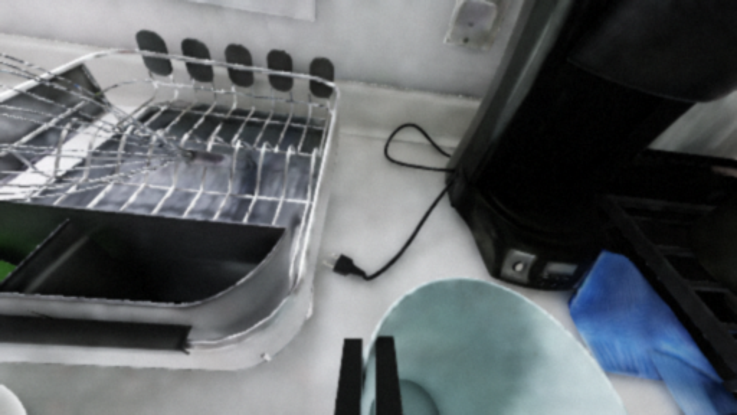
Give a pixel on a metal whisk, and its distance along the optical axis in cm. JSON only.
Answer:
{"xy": [208, 159], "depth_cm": 26.1}

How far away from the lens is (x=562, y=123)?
35.6 cm

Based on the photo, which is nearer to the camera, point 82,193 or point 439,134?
point 82,193

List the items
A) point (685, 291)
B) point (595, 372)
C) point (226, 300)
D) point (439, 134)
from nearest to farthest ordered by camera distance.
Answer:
point (595, 372)
point (226, 300)
point (685, 291)
point (439, 134)

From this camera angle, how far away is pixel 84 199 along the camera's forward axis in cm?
30.7

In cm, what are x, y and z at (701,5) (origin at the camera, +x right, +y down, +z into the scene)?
(21.3, -12.9, 16.2)

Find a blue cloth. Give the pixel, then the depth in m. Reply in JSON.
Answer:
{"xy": [612, 306], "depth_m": 0.304}

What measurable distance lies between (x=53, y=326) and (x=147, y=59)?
0.411 m

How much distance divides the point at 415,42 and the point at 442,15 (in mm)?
52

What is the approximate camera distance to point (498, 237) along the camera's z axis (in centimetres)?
30.6

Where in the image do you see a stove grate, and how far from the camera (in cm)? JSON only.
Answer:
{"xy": [608, 203], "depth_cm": 39.7}

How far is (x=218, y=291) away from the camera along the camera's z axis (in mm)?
194

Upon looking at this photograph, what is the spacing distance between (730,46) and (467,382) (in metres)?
0.275

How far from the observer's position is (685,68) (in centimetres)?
18.3

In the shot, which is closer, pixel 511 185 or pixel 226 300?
pixel 226 300

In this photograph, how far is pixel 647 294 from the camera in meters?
0.318

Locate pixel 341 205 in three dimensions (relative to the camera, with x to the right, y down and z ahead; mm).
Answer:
(-39, -3, 374)

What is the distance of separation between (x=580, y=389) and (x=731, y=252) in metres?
0.415

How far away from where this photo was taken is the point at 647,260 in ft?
1.101

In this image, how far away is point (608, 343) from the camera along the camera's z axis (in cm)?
28.0
